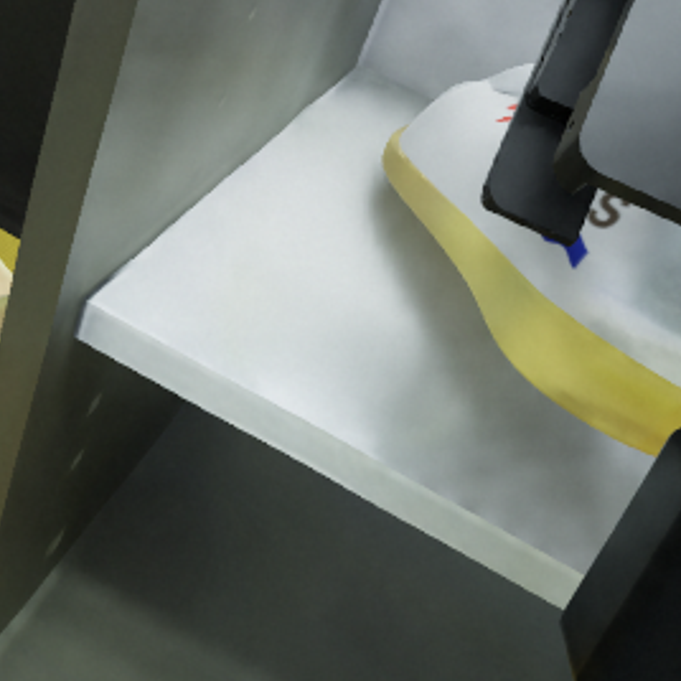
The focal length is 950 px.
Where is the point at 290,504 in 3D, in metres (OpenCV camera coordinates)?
(-0.029, 0.089, 0.530)

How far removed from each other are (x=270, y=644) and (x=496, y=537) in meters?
0.218

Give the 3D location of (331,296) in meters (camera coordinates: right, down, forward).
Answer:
(-0.004, -0.016, 0.331)

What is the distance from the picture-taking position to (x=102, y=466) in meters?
0.425

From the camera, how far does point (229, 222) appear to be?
0.343 metres

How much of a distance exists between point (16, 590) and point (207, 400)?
0.546 ft

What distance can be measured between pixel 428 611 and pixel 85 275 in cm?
31.2

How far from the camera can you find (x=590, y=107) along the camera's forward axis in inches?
6.26

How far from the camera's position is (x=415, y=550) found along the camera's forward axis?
0.542m

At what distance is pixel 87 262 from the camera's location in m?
0.268

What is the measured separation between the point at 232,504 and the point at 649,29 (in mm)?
394

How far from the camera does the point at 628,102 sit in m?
0.160

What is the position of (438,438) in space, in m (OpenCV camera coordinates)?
(0.029, 0.029, 0.293)

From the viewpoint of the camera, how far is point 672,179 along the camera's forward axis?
0.159m

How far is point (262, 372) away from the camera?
0.284 metres

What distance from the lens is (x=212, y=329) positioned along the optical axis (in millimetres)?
290
